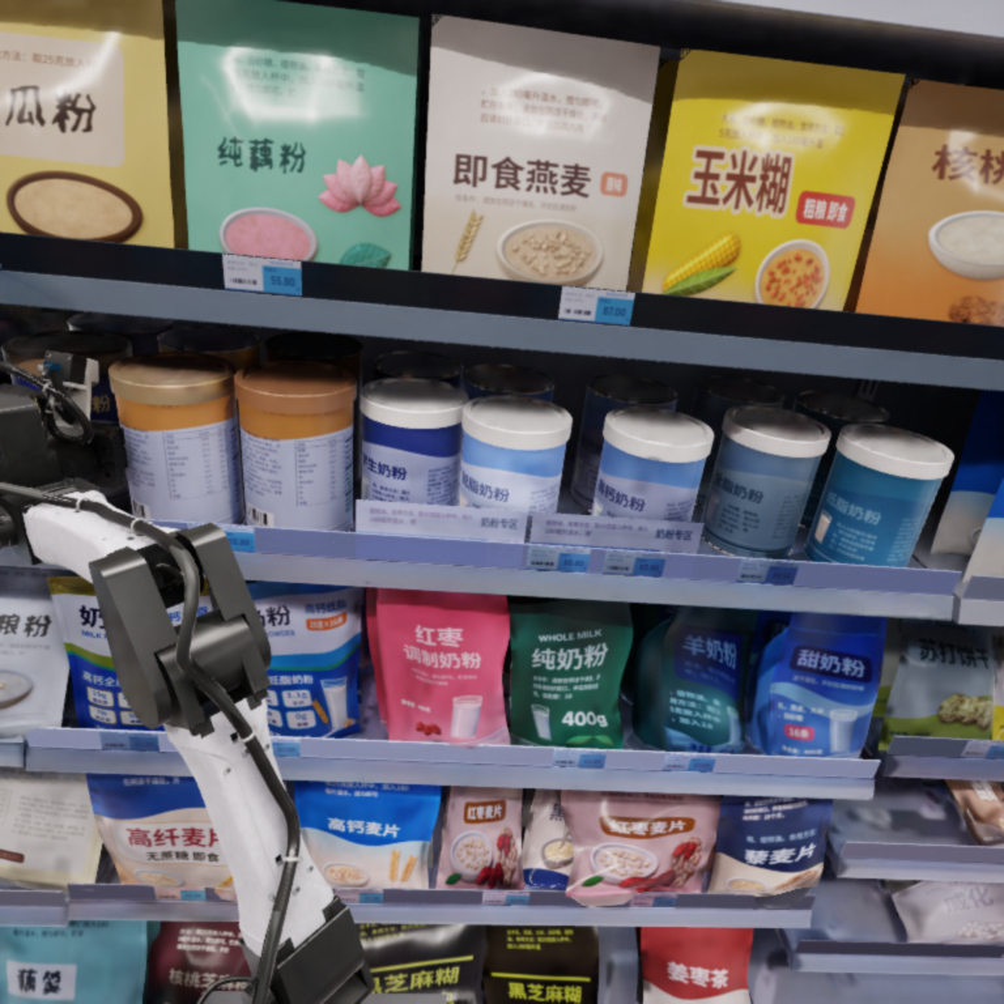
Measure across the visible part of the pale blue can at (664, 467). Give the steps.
Physical size ≈ 11.9 cm
Edges: (601, 458), (701, 473)
Size in pixels = √((701 - 601)² + (473 - 458)²) = 101 px
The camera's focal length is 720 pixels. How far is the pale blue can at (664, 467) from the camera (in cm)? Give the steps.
Depth = focal length · physical size / size in pixels = 720 · 11.9 / 101 = 84.8 cm
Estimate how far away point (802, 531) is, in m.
1.032
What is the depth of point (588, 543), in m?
0.857
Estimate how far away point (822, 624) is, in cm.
97.7
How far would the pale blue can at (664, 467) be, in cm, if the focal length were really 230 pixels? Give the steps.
Depth = focal length · physical size / size in pixels = 230 · 11.9 / 101 = 27.1 cm
